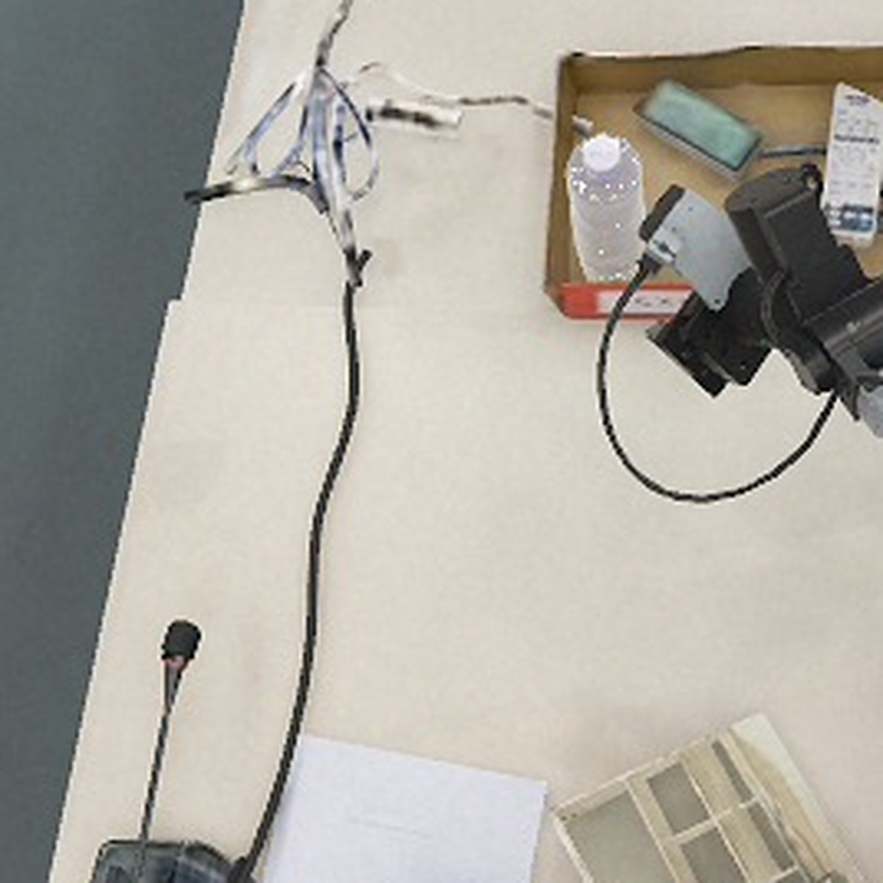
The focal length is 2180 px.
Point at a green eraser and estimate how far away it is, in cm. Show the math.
Pixel: (660, 110)
Endpoints: (643, 95), (754, 159)
Size in pixels = √((754 − 643)² + (159 − 95)²) = 128 px
Real size ≈ 11.1 cm
Depth = focal length × real size / size in pixels = 2180 × 11.1 / 128 = 189.0 cm
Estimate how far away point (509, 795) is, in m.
1.761
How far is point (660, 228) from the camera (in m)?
1.490
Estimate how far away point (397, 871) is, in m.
1.756
